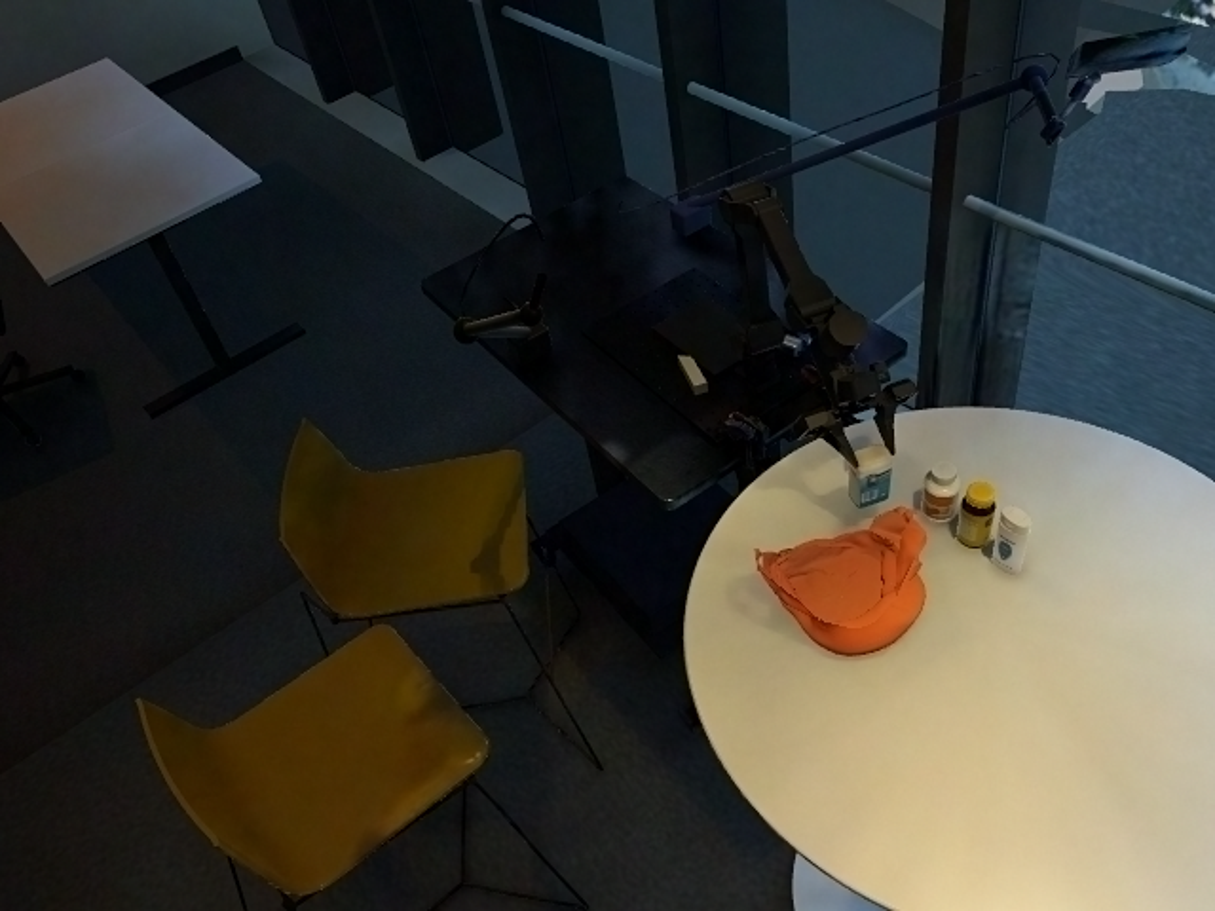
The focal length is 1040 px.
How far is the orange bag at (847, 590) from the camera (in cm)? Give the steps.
Physical span ≈ 20.2 cm
Endpoints: (786, 608), (918, 570)
Apparent span = √((918 - 786)² + (608 - 570)²) = 137 px
Depth = focal length × physical span / apparent span = 1040 × 20.2 / 137 = 153.3 cm
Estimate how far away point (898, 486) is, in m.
1.720
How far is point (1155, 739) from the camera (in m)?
1.365
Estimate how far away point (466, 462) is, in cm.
239.7
